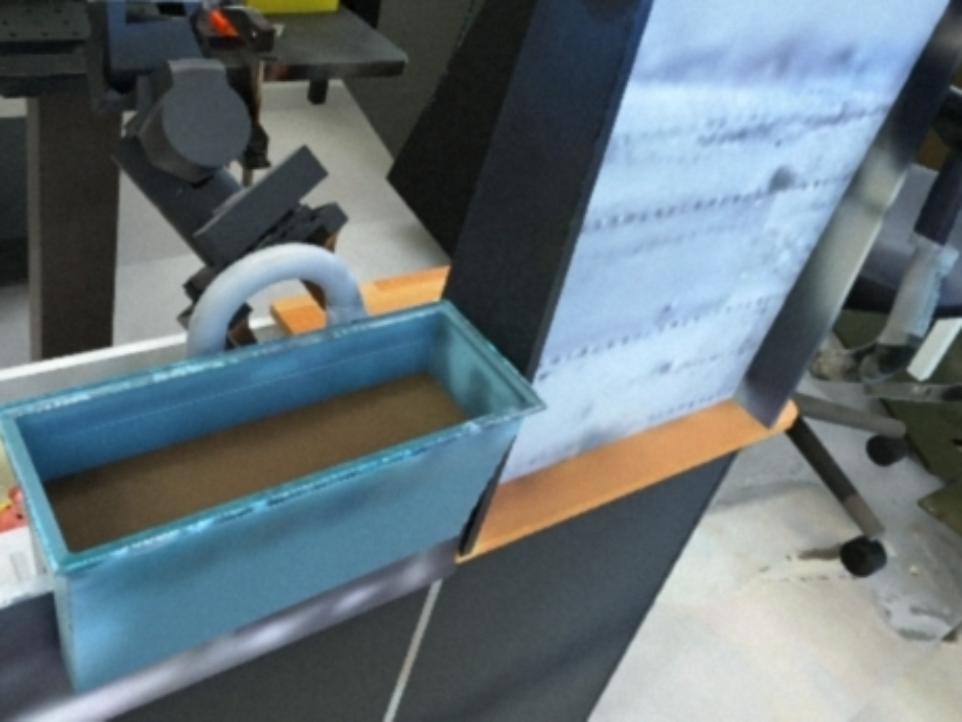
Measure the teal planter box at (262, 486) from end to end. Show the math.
Actual span ≈ 25.9 cm
Endpoints: (31, 551), (547, 407)
Span in the image = sqrt((547 - 31)^2 + (551 - 407)^2) = 536 px
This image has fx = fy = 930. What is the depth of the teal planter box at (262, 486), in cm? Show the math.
Distance = focal length * actual span / span in the image = 930 * 25.9 / 536 = 44.9 cm
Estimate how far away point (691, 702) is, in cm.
125.3
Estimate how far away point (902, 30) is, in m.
0.63
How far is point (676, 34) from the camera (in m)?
0.50
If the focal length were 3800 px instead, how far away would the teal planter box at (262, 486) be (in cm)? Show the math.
Distance = focal length * actual span / span in the image = 3800 * 25.9 / 536 = 183.6 cm
